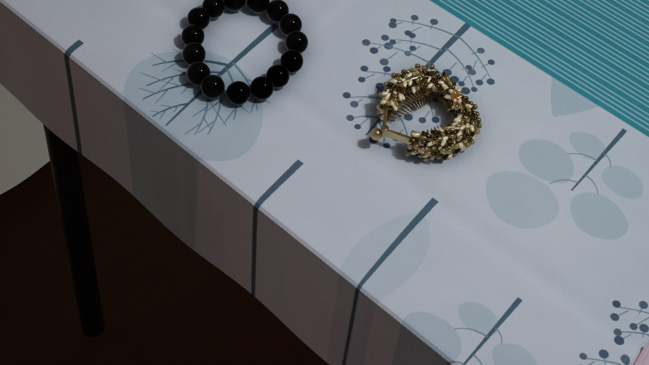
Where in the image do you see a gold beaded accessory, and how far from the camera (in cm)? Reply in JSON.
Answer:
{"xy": [467, 115], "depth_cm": 80.0}

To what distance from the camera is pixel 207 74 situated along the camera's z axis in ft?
2.673

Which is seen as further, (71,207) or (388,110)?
(71,207)

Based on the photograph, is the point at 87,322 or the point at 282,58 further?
the point at 87,322

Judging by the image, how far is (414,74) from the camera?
32.02 inches

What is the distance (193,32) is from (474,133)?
0.644ft

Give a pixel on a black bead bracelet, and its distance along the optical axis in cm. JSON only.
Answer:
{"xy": [239, 88], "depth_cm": 80.5}

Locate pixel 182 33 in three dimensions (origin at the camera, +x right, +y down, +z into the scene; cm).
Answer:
(-9.4, -9.9, 83.4)

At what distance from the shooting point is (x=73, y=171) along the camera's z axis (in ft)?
4.109

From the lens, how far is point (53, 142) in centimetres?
120.8

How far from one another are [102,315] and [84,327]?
0.026 m

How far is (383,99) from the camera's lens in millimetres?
803

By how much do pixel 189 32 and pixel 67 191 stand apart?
19.19 inches

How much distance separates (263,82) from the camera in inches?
31.83

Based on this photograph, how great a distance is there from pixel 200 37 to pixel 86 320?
2.419ft

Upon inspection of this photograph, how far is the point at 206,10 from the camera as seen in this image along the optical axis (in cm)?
84.8

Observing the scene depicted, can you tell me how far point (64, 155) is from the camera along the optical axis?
1226 mm

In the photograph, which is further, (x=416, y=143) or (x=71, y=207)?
(x=71, y=207)

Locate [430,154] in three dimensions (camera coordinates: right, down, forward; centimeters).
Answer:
(6.6, -1.7, 78.7)
